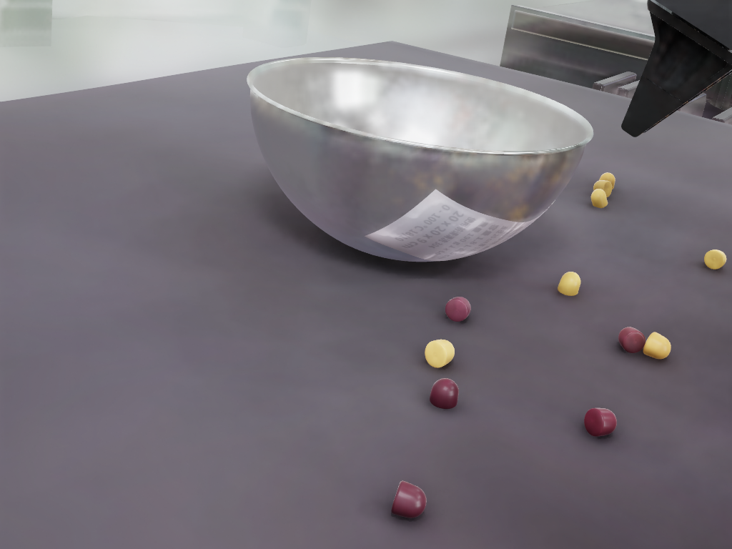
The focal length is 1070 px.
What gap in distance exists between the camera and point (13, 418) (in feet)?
1.41

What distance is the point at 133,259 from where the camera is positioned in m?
0.60

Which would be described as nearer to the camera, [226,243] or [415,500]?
[415,500]

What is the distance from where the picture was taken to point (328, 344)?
533mm

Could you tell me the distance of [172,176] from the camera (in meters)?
0.74

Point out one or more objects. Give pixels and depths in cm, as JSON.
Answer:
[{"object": "yellow candy", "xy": [442, 354], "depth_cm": 52.1}, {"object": "steel bowl", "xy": [465, 196], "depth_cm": 57.2}, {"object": "red candy", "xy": [604, 425], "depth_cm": 47.8}]

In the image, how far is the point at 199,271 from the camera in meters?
0.59

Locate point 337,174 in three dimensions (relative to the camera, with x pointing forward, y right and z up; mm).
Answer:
(575, -15, 54)

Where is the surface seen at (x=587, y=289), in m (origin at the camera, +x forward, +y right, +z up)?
(0.654, 0.135, -0.009)

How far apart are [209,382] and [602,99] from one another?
83.6cm

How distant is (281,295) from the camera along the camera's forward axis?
0.58 metres

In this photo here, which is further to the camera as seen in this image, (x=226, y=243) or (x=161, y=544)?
(x=226, y=243)

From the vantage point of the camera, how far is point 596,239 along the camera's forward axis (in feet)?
2.45

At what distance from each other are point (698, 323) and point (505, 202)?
0.14m

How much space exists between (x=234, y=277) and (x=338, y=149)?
0.09m

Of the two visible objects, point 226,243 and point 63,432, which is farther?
point 226,243

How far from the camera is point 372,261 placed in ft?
2.12

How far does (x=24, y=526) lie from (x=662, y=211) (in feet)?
1.95
